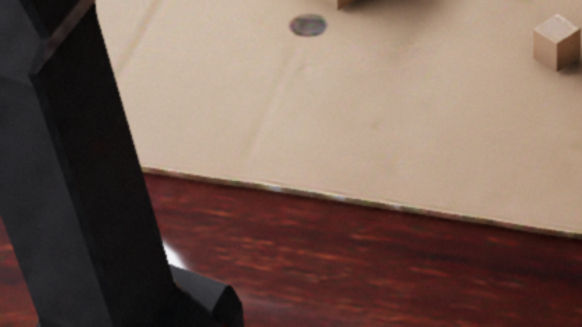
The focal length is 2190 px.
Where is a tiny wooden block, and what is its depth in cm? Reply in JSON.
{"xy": [560, 49], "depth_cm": 117.2}
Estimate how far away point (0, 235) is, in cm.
109.1
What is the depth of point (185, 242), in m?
1.086
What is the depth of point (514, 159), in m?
1.126
